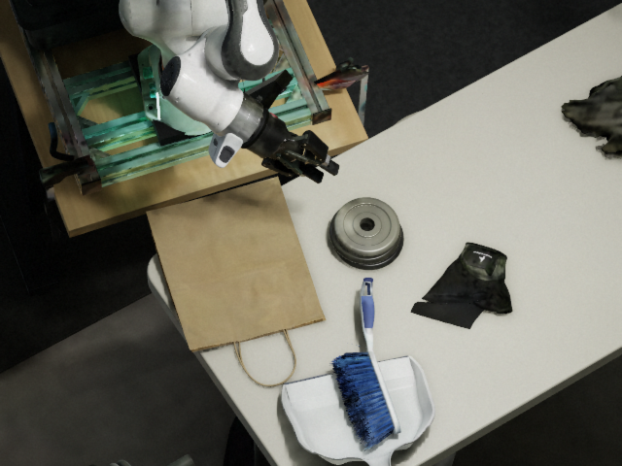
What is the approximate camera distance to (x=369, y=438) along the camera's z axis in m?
4.30

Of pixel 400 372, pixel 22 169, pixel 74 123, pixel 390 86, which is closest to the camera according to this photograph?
pixel 400 372

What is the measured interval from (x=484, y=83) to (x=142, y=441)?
45.46 inches

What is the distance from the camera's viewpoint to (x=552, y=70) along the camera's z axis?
473.1 cm

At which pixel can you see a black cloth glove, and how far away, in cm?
(479,286), 447.6 cm

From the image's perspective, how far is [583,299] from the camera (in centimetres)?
448.5

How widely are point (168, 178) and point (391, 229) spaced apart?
1.652 ft

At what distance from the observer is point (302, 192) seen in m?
4.58

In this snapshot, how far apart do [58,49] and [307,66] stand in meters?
0.50

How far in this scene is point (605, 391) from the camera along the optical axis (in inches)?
211.16

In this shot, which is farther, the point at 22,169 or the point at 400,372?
the point at 22,169

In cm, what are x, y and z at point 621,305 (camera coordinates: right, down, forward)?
(56.1, 13.1, 448.1)

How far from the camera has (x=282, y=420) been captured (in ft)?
14.28

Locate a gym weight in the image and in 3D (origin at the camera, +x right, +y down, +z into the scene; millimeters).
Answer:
(397,254), at (157, 40, 4510)

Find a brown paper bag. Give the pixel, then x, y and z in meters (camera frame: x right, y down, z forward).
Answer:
(249,249), at (-0.112, 0.031, 4.510)

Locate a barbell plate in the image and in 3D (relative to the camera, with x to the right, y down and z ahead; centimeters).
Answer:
[360,210], at (9.0, -4.2, 452.2)

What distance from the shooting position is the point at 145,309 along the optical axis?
5.44 metres

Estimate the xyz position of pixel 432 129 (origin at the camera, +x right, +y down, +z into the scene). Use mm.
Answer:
(229, -195, 4660)

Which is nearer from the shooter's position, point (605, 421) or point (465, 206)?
point (465, 206)

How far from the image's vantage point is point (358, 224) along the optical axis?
14.776 feet

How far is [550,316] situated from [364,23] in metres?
1.53
